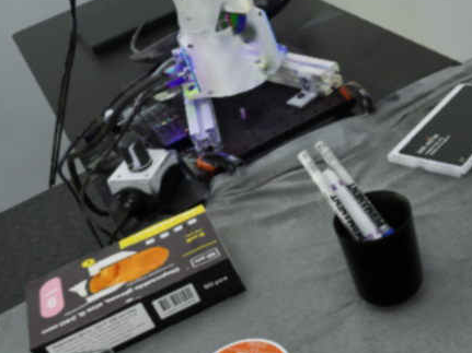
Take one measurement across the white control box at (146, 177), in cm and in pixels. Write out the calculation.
True size ≈ 9.2 cm
Opposite edges: (119, 167), (176, 189)
Size in pixels = √((176 - 119)² + (189 - 167)²) = 61 px
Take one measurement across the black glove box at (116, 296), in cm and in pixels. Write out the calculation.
True size ≈ 24.1 cm
Opposite edges: (28, 337), (224, 246)
Size in pixels = √((224 - 28)² + (337 - 246)²) = 216 px
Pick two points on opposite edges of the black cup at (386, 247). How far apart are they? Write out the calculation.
True size ≈ 7.8 cm
Opposite edges: (345, 261), (417, 237)
Size in pixels = √((417 - 345)² + (261 - 237)²) = 76 px
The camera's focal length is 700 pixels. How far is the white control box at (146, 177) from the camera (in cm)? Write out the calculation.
Depth = focal length × true size / size in pixels = 700 × 9.2 / 61 = 105.6 cm
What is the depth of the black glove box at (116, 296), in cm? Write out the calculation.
Depth = focal length × true size / size in pixels = 700 × 24.1 / 216 = 78.1 cm
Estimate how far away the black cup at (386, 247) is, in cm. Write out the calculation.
Depth = focal length × true size / size in pixels = 700 × 7.8 / 76 = 71.8 cm
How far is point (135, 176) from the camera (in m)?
1.03
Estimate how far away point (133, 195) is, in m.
1.03
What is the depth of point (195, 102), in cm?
117.7
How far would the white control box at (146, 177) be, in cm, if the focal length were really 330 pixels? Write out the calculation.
Depth = focal length × true size / size in pixels = 330 × 9.2 / 61 = 49.8 cm
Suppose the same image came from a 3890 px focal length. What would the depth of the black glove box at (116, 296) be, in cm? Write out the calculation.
Depth = focal length × true size / size in pixels = 3890 × 24.1 / 216 = 434.0 cm
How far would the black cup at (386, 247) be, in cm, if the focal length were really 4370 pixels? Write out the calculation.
Depth = focal length × true size / size in pixels = 4370 × 7.8 / 76 = 448.5 cm
